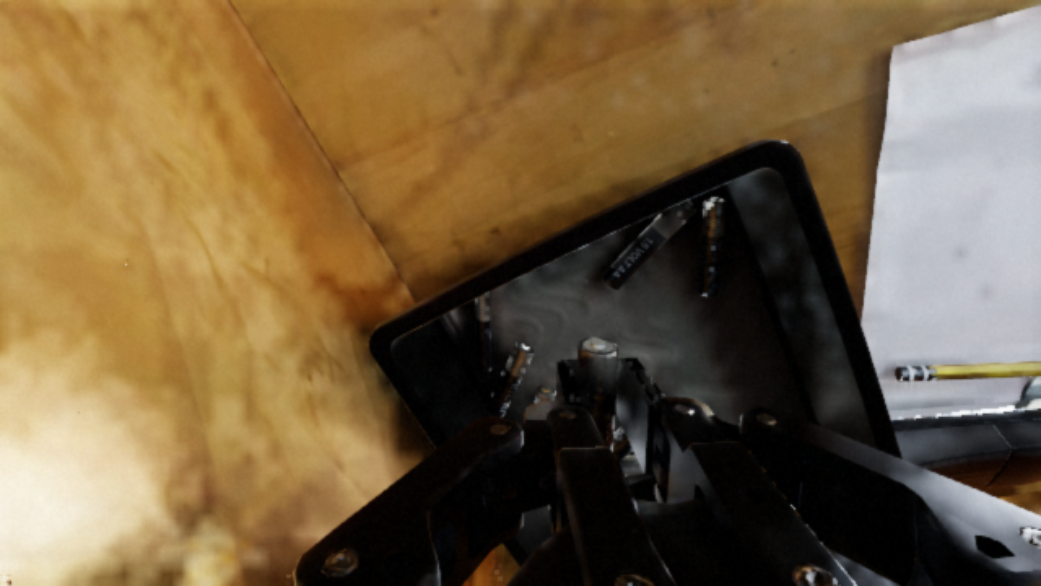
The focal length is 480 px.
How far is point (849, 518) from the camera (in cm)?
10.3
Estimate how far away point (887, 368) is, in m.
0.256
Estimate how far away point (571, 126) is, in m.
0.204
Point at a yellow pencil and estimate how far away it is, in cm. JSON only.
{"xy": [983, 370], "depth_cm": 24.3}
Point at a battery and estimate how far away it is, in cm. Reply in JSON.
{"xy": [713, 253], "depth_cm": 20.8}
